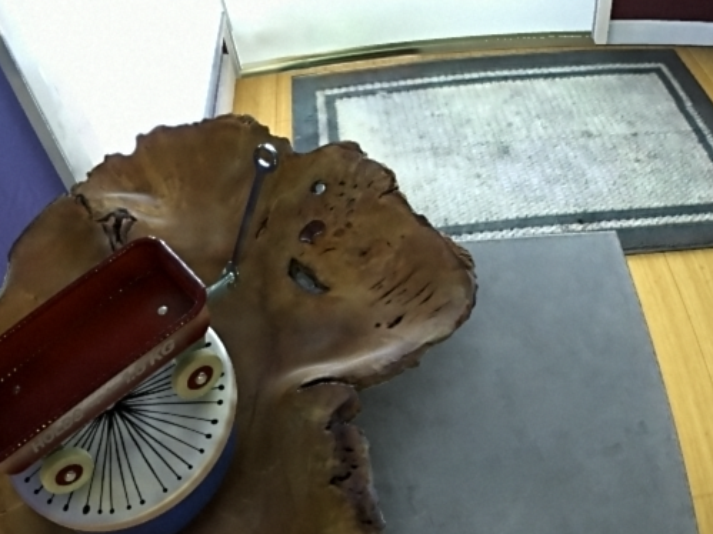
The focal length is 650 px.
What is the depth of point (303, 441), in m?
0.239
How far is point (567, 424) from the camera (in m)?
0.263
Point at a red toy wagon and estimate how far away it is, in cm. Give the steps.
Location: (125, 300)
Endpoints: (94, 265), (193, 398)
Apparent span = √((193 - 94)² + (398 - 265)²) = 166 px
Actual span ≈ 6.3 cm
Distance = focal length × actual span / apparent span = 650 × 6.3 / 166 = 24.7 cm
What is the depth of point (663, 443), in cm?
24.8
